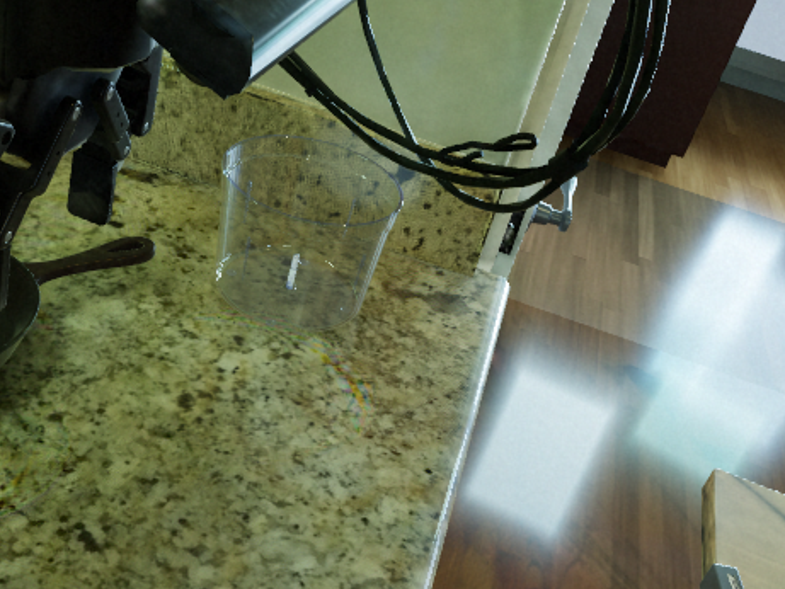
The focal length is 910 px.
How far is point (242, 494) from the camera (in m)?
0.54
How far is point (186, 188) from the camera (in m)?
0.82
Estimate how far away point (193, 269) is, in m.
0.72
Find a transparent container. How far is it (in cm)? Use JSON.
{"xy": [293, 213], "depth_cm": 75.2}
